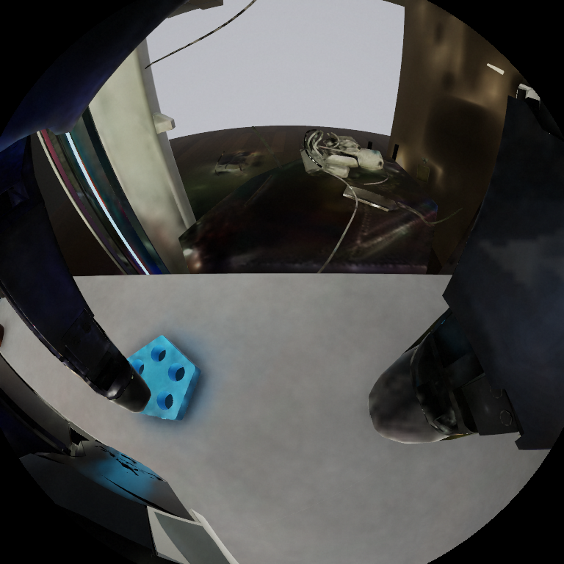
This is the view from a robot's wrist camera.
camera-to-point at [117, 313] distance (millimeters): 142
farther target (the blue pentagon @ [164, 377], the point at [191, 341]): point at [191, 341]
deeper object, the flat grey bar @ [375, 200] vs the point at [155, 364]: flat grey bar @ [375, 200]
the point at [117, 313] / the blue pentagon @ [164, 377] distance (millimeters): 82
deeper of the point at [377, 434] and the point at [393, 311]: point at [393, 311]
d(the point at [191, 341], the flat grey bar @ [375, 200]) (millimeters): 529
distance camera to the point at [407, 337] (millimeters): 127
